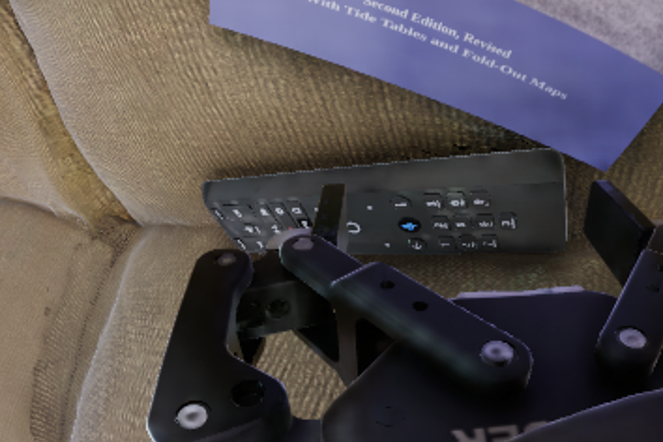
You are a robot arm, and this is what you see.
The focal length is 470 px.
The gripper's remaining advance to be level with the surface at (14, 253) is 0.12 m.
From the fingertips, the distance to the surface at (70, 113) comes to 0.25 m.
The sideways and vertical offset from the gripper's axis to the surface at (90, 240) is 0.27 m to the left and 0.11 m down.
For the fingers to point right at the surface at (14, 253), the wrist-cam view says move down.
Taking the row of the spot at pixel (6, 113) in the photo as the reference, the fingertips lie below it.
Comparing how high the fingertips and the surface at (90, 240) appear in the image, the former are higher.
